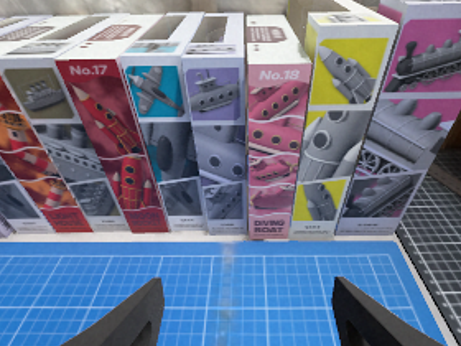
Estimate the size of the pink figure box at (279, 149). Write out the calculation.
Actual span ~ 21.8 cm
Endpoints: (279, 15), (279, 238)
Span in the image = 238 - 15 = 223 px
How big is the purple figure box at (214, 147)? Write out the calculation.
Actual span ~ 21.7 cm
Endpoints: (211, 13), (217, 235)
Span in the image = sqrt((217 - 211)**2 + (235 - 13)**2) = 222 px
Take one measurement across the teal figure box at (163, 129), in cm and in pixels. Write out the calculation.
Actual span ~ 17.6 cm
Endpoints: (161, 19), (165, 210)
Span in the image = sqrt((165 - 161)**2 + (210 - 19)**2) = 191 px
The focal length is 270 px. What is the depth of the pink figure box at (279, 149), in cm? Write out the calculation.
Distance = focal length * actual span / span in the image = 270 * 21.8 / 223 = 26.4 cm
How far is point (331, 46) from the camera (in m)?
0.162
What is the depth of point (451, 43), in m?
0.163
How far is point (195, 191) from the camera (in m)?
0.254
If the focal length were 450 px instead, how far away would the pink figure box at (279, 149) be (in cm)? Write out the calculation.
Distance = focal length * actual span / span in the image = 450 * 21.8 / 223 = 44.0 cm
